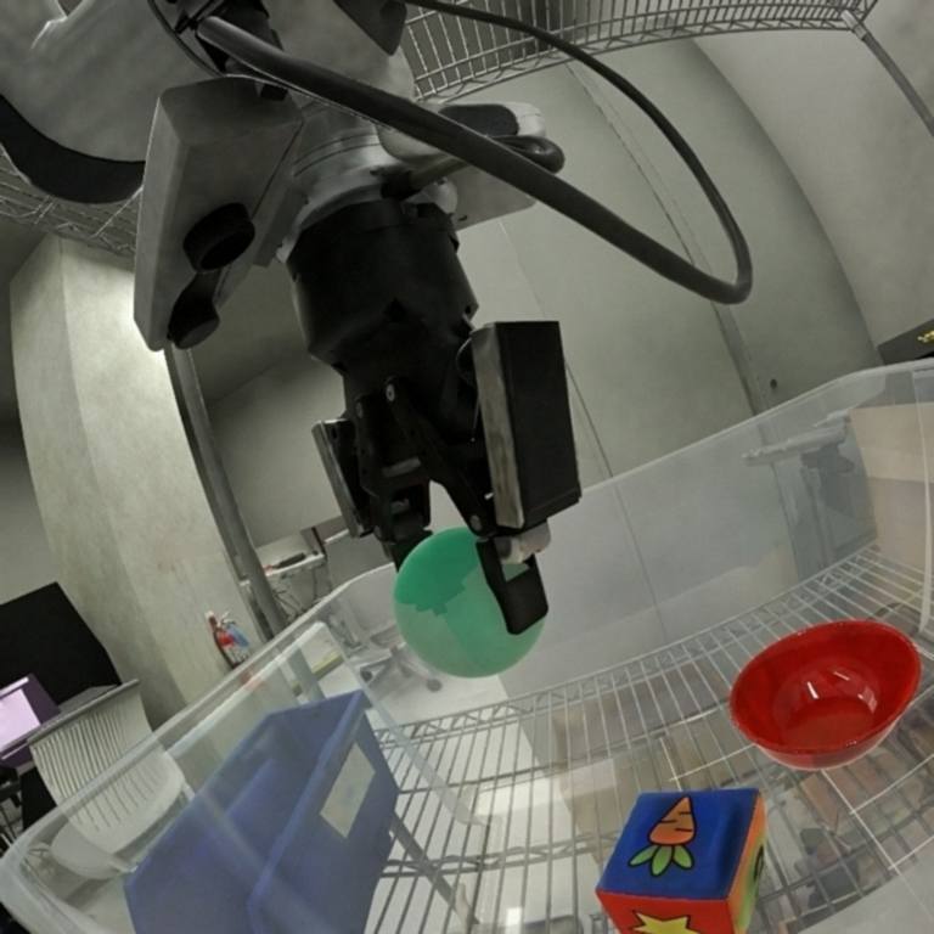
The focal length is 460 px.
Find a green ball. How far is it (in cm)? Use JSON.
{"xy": [443, 629], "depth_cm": 15.9}
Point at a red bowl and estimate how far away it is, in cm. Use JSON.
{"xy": [808, 679], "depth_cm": 30.4}
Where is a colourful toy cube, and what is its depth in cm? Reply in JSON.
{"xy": [675, 847], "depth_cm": 16.9}
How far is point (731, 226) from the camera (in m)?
0.125
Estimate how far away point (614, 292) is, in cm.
108.6
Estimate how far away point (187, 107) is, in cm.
7.1
